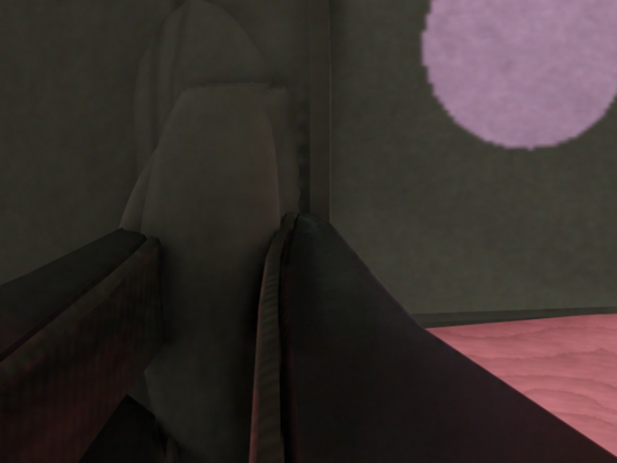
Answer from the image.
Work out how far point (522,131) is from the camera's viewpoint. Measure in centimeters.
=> 14.8 cm
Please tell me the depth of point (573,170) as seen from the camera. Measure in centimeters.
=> 14.9 cm
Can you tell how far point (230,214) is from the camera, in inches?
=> 2.5 in
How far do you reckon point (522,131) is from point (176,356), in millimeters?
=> 106 mm
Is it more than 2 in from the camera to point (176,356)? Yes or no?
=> yes
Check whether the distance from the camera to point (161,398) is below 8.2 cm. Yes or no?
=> yes
